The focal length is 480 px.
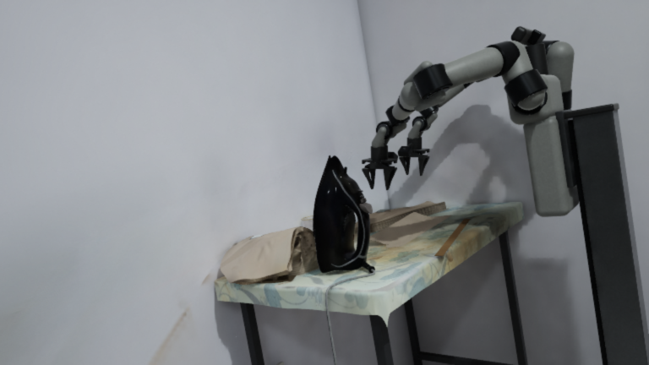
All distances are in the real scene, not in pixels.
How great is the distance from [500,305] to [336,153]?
95.4 centimetres

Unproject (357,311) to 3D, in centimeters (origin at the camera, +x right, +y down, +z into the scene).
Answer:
(7.8, 30.2, 113.0)

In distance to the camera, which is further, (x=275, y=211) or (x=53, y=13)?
(x=275, y=211)

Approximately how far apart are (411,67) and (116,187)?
1378mm

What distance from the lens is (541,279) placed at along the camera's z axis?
1936 millimetres

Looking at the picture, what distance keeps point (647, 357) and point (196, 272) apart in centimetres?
131.1

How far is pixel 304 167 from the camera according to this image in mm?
1876

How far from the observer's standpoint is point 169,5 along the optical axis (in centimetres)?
146.2

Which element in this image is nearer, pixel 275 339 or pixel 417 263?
pixel 417 263

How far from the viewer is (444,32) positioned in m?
2.02

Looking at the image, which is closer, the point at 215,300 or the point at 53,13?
the point at 53,13

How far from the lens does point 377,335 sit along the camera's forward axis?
1.20 meters

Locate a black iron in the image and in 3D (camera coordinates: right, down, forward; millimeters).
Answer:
(328, 214), at (10, 85, 1287)

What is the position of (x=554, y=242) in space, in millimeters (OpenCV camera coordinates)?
(899, 236, 1882)

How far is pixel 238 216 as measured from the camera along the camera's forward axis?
1.60 metres

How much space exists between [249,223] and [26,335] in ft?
2.35

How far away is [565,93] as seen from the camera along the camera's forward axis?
150.8cm

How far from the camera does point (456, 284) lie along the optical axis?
217.1 cm

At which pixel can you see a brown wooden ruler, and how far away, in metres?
[460, 227], 1.626 metres
